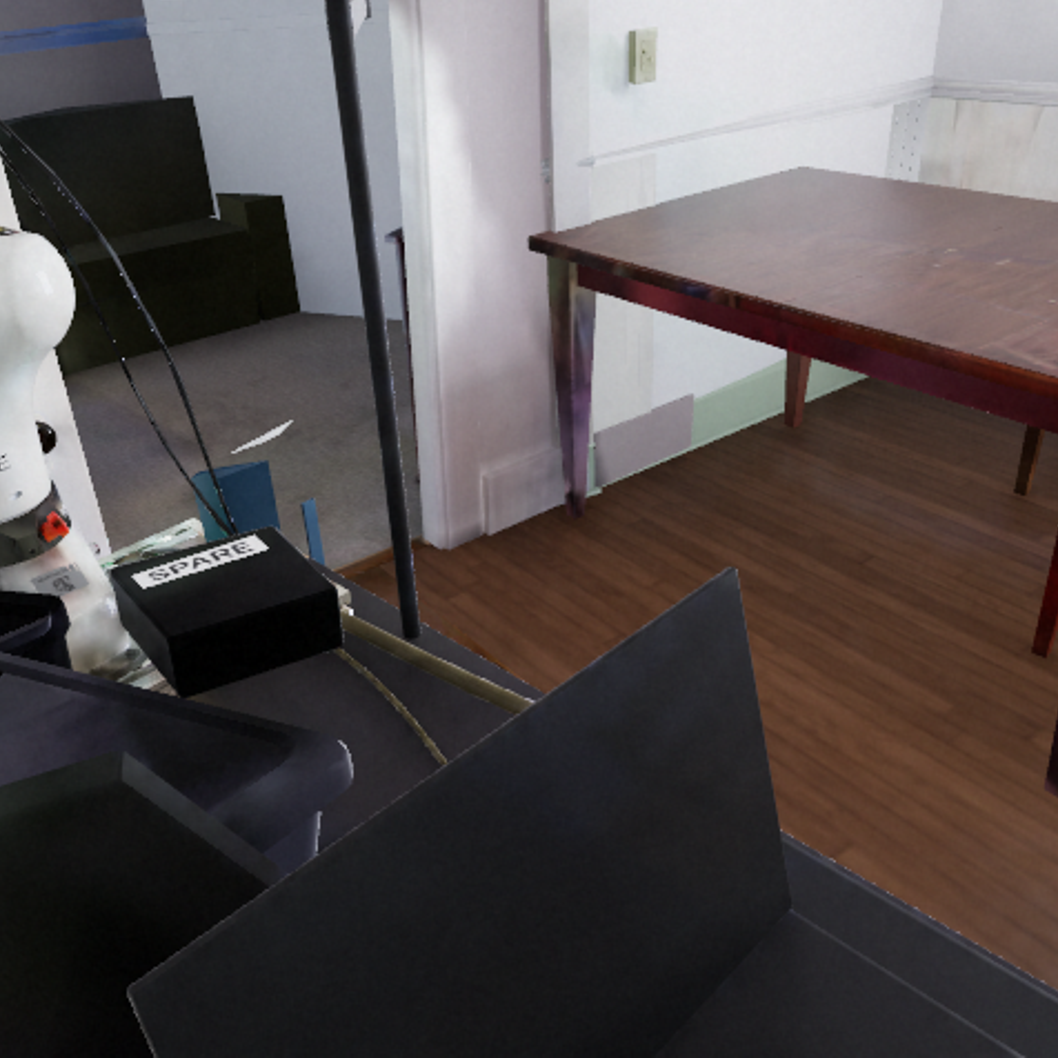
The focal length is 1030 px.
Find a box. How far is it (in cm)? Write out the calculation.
Location: (241, 585)
Edge pixels: (131, 637), (333, 583)
Apparent size = sqrt((333 - 131)^2 + (637 - 583)^2) = 209 px
Physical size ≈ 15.4 cm
Depth = focal length * physical size / apparent size = 1030 * 15.4 / 209 = 75.9 cm
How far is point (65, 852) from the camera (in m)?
0.43
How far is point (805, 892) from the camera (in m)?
0.62
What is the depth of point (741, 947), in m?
0.56
